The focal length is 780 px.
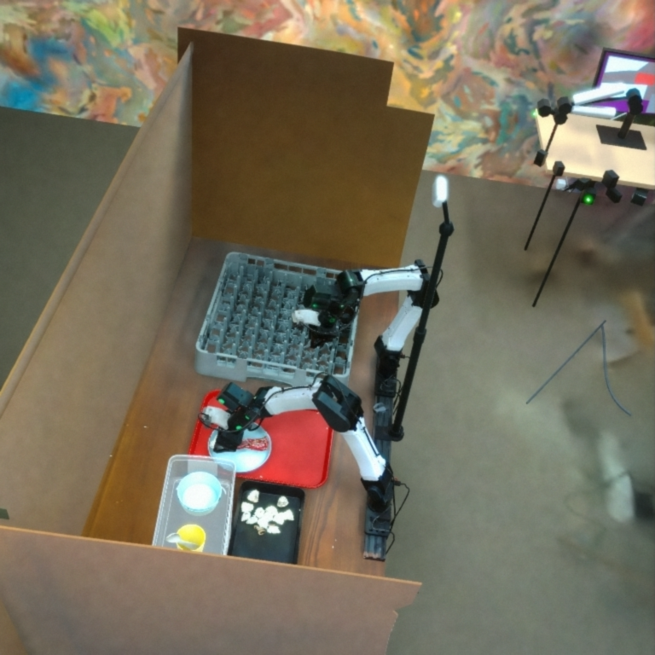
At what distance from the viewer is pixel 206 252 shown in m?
2.925

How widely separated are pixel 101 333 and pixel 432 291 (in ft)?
2.747

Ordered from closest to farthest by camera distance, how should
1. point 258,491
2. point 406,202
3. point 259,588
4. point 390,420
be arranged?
point 259,588 → point 258,491 → point 390,420 → point 406,202

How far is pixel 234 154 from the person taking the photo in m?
2.704

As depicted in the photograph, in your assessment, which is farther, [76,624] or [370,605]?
[76,624]

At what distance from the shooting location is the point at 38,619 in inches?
63.70

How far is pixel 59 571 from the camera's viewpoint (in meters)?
1.431

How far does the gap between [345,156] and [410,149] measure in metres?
0.221

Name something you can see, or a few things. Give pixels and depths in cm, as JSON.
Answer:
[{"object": "light blue bowl", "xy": [200, 485], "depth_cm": 220.8}, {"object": "gray dishwasher rack", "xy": [234, 265], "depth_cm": 281.5}, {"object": "black tray", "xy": [289, 548], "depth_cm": 212.7}]

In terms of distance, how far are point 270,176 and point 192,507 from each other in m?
1.198

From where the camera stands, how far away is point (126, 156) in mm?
1923

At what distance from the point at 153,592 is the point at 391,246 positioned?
175.0 centimetres

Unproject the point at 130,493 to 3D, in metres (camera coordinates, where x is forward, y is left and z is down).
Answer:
(2.190, 0.550, 0.464)

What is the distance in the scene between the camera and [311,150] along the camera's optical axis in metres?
2.658

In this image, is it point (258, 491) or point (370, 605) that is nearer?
point (370, 605)

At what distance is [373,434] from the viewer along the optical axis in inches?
94.81

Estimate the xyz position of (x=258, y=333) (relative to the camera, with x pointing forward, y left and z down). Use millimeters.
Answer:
(2669, 234, 19)

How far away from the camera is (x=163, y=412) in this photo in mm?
2395
